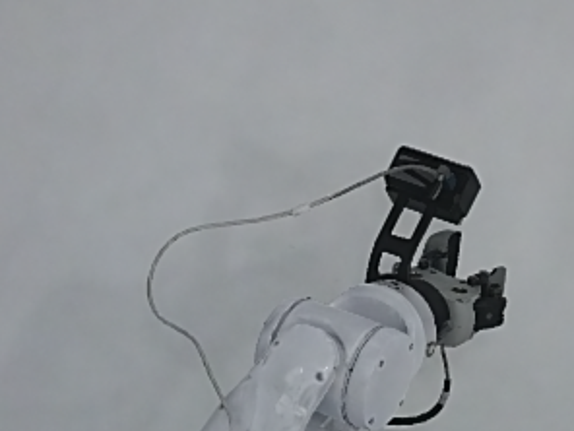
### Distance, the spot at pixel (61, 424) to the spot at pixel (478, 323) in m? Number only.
0.36

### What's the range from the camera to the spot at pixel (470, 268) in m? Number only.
2.99

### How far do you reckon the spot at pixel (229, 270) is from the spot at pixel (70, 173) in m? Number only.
0.15

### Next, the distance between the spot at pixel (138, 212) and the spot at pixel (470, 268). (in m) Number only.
0.28

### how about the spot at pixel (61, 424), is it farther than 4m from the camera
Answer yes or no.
no

